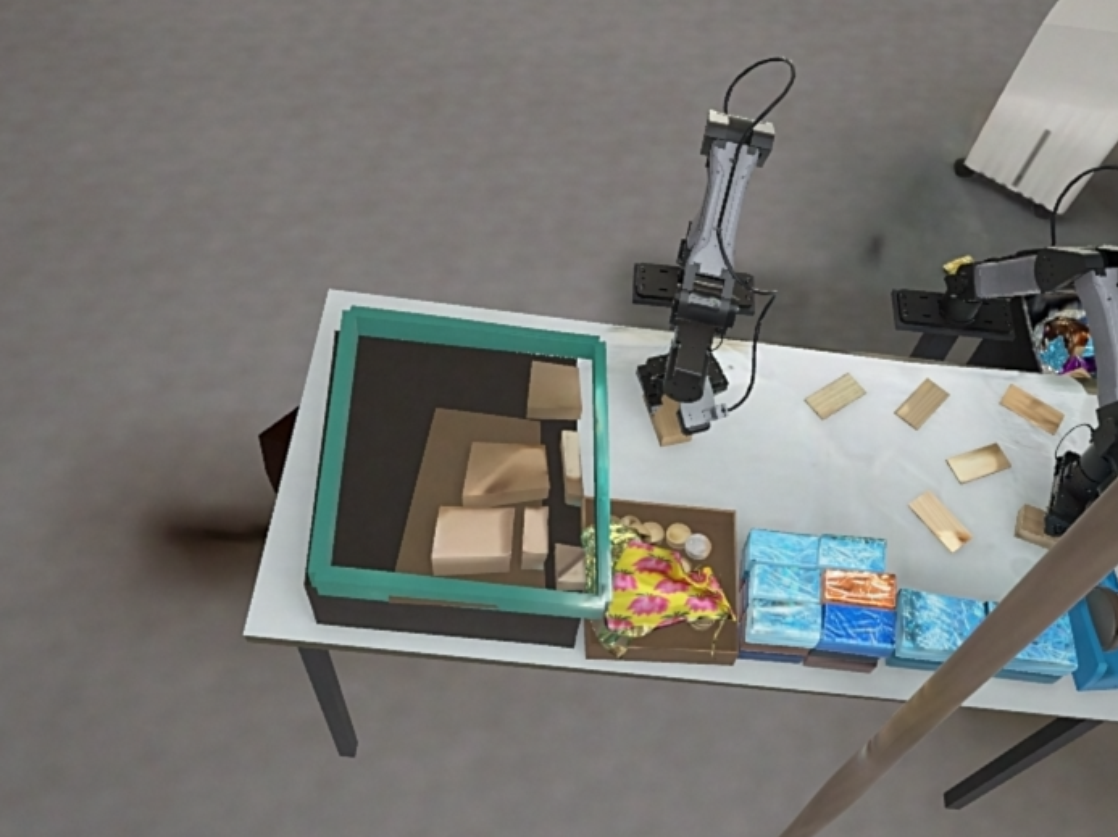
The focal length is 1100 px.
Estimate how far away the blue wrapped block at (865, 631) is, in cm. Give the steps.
Physical size: about 10.1 cm
Edge pixels: (821, 625), (894, 635)
Size in the image = sqrt((894 - 821)^2 + (635 - 625)^2) = 74 px
Distance from the camera = focal length * physical size / size in the image = 1100 * 10.1 / 74 = 150.1 cm
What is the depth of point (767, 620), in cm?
147.6
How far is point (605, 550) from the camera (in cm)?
141.7
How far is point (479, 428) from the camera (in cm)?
152.0
